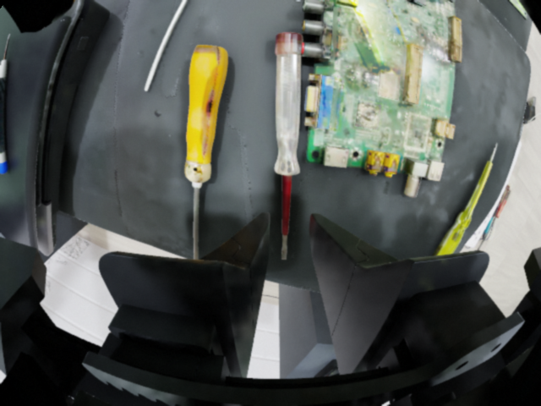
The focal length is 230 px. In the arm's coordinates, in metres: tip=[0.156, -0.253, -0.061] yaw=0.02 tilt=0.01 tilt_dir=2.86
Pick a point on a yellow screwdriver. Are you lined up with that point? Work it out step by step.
Yellow screwdriver: at (448, 244)
Spot straight below the gripper: (286, 197)
Offset right in the image ≈ 0.142 m
Offset up in the image ≈ -0.038 m
Image right, in the arm's axes = (cos(yaw), sin(yaw)) = (cos(0.02), sin(0.02)) = (1.000, 0.020)
Image up, in the arm's axes = (-sin(yaw), cos(yaw)) = (-0.020, 1.000)
Move = offset right * image right + offset up * image up = 0.142 * (1.000, 0.020) + (-0.038) * (-0.020, 1.000) = (0.143, -0.035) m
Goal = tip + move = (0.156, -0.253) + (0.143, -0.035) = (0.299, -0.288) m
Distance to move = sqrt(0.143^2 + (-0.035)^2) = 0.147 m
Lined up (within 0.02 m)? 0.147 >= 0.02, so no
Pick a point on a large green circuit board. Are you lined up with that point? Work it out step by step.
Large green circuit board: at (368, 95)
Spot straight below the gripper: (286, 197)
Offset right in the image ≈ 0.047 m
Offset up in the image ≈ 0.066 m
Image right, in the arm's axes = (cos(yaw), sin(yaw)) = (cos(0.02), sin(0.02)) = (1.000, 0.020)
Image up, in the arm's axes = (-sin(yaw), cos(yaw)) = (-0.020, 1.000)
Move = offset right * image right + offset up * image up = 0.047 * (1.000, 0.020) + 0.066 * (-0.020, 1.000) = (0.046, 0.067) m
Goal = tip + move = (0.156, -0.253) + (0.046, 0.067) = (0.202, -0.186) m
Distance to move = sqrt(0.046^2 + 0.067^2) = 0.081 m
Lined up (within 0.02 m)? 0.081 >= 0.02, so no
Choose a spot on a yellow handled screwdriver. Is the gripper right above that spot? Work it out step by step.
Yellow handled screwdriver: at (204, 112)
Spot straight below the gripper: (286, 197)
Offset right in the image ≈ -0.046 m
Offset up in the image ≈ 0.052 m
Image right, in the arm's axes = (cos(yaw), sin(yaw)) = (cos(0.02), sin(0.02)) = (1.000, 0.020)
Image up, in the arm's axes = (-sin(yaw), cos(yaw)) = (-0.020, 1.000)
Move = offset right * image right + offset up * image up = -0.046 * (1.000, 0.020) + 0.052 * (-0.020, 1.000) = (-0.047, 0.051) m
Goal = tip + move = (0.156, -0.253) + (-0.047, 0.051) = (0.109, -0.202) m
Distance to move = sqrt((-0.047)^2 + 0.051^2) = 0.069 m
Lined up (within 0.02 m)? 0.069 >= 0.02, so no
